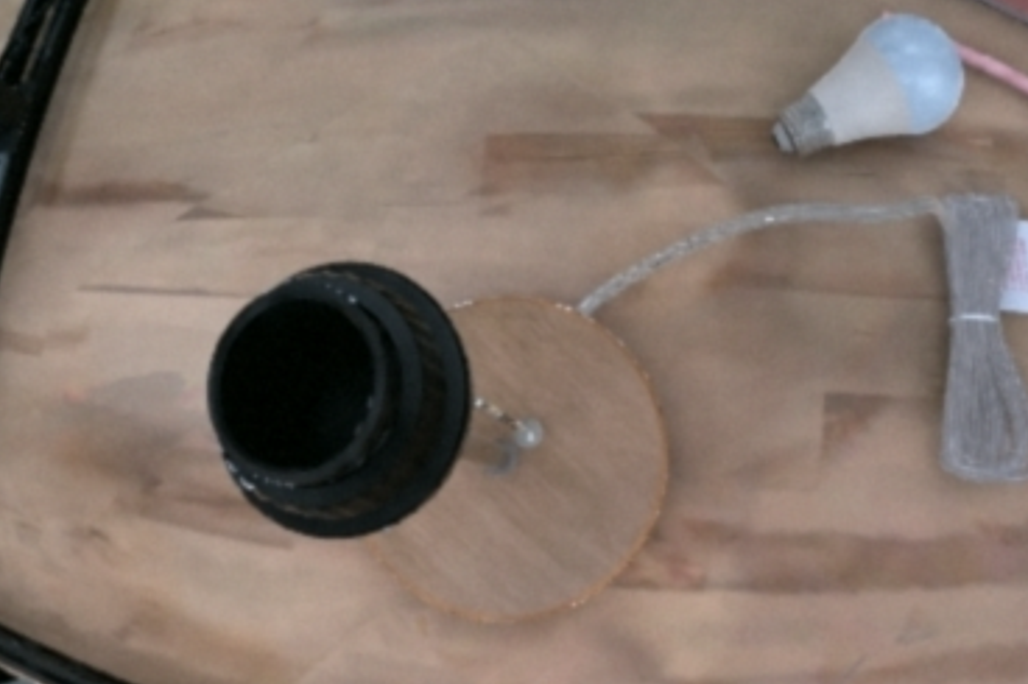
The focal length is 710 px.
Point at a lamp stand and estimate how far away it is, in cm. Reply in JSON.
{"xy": [557, 487], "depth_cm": 27.8}
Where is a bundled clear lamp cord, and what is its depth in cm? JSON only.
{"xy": [984, 367], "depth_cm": 24.1}
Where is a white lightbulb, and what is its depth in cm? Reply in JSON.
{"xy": [847, 104], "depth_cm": 27.7}
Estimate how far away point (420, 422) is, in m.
0.119
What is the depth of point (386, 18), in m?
0.409
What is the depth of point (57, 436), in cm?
40.5
